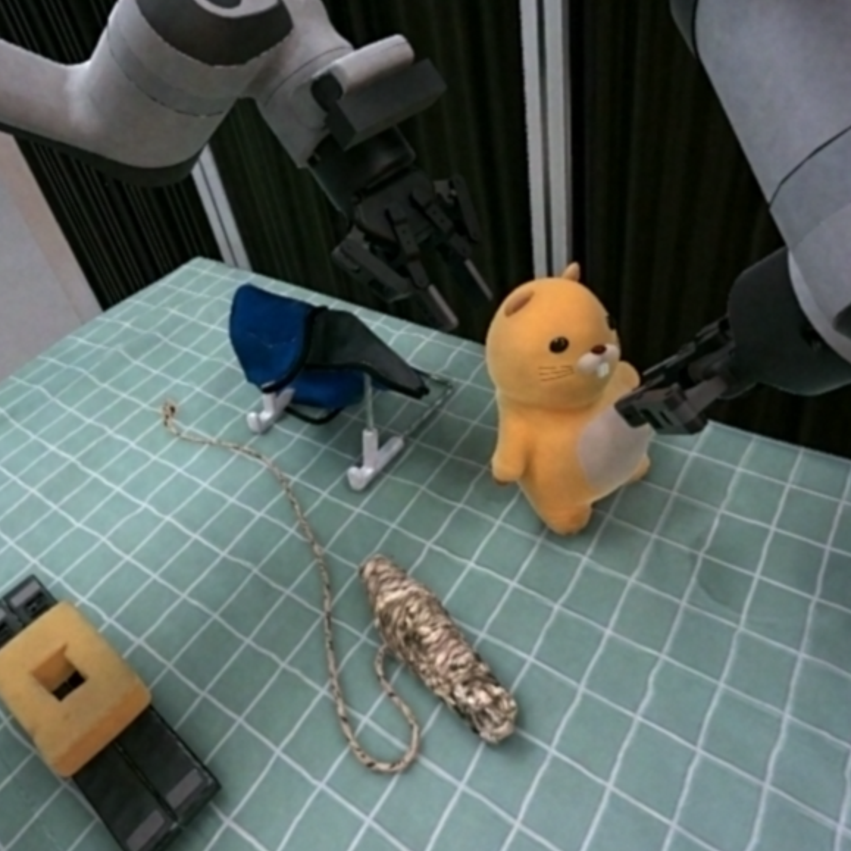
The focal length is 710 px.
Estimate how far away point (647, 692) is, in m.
0.463
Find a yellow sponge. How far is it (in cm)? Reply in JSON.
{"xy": [16, 663], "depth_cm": 50.2}
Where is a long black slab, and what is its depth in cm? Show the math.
Location: (115, 787)
Edge pixels: (105, 745), (183, 829)
Apparent size = √((183 − 105)² + (829 − 745)²) = 115 px
Real size ≈ 7.8 cm
Distance from the camera = focal length × real size / apparent size = 710 × 7.8 / 115 = 48.2 cm
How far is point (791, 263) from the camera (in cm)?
32.8
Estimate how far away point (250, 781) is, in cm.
46.1
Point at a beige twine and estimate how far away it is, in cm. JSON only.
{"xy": [410, 756], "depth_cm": 45.2}
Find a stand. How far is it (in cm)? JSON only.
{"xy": [372, 457], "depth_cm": 63.9}
